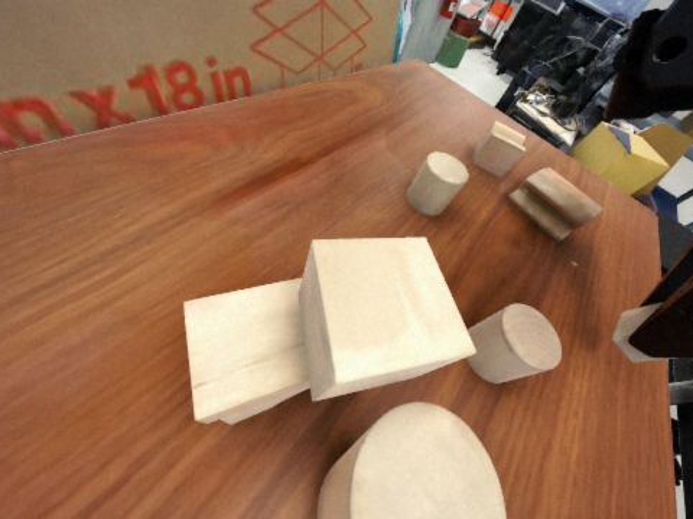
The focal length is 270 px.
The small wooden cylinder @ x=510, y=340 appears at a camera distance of 4.2 in.
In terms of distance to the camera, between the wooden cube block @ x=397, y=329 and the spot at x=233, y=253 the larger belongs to the spot at x=233, y=253.
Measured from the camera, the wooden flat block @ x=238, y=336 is 2.8 in away.
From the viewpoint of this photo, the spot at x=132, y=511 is 3.2 in away.
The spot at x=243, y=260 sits 5.2 in from the camera.
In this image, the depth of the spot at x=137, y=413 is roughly 3.6 in.
